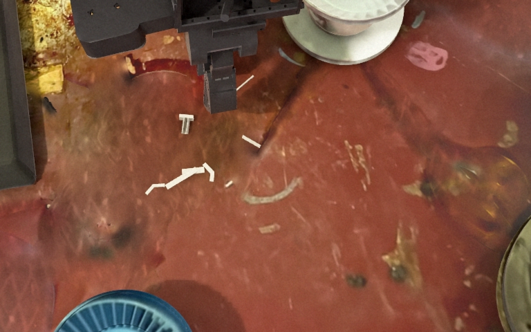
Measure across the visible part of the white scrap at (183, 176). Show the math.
Actual span: about 3.5 cm
Endpoints: (166, 187), (196, 169)
Span in the image = sqrt((196 - 166)^2 + (187 - 169)^2) = 35 px
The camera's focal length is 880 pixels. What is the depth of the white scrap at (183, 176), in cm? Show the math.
Distance from the camera = focal length * actual span / span in the image = 880 * 3.5 / 35 = 88.0 cm
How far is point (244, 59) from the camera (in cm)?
93.6
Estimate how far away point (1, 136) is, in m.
0.83
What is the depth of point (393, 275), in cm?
87.0
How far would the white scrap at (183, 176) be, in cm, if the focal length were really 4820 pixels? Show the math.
Distance from the camera = focal length * actual span / span in the image = 4820 * 3.5 / 35 = 482.0 cm
